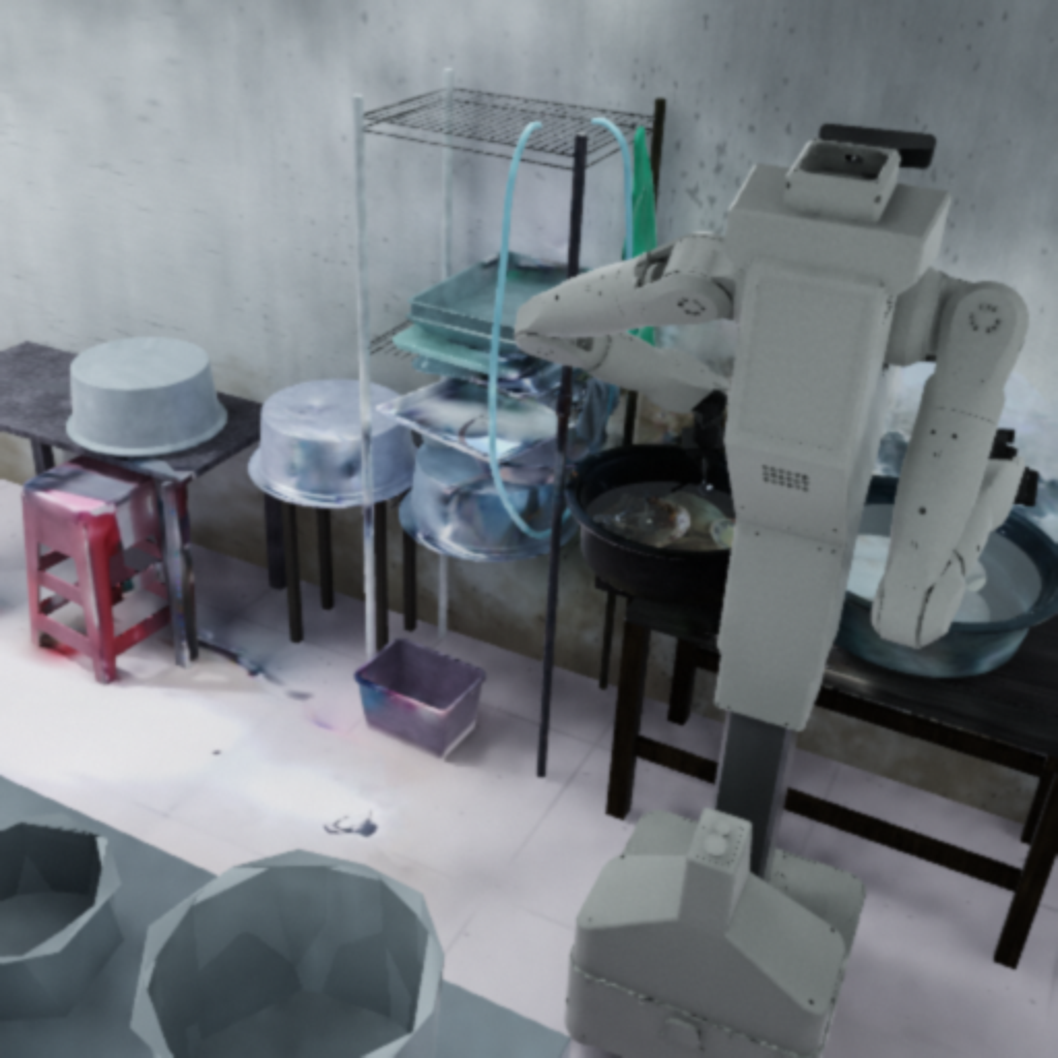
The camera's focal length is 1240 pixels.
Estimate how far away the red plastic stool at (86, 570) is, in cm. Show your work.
True span: about 37.4 cm
Endpoints: (27, 577), (162, 563)
Span in the image = sqrt((162 - 27)^2 + (577 - 563)^2) = 136 px
Depth = focal length * true span / span in the image = 1240 * 37.4 / 136 = 341.0 cm
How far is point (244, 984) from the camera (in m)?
1.58
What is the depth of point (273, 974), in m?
1.60
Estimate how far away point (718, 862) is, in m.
2.12
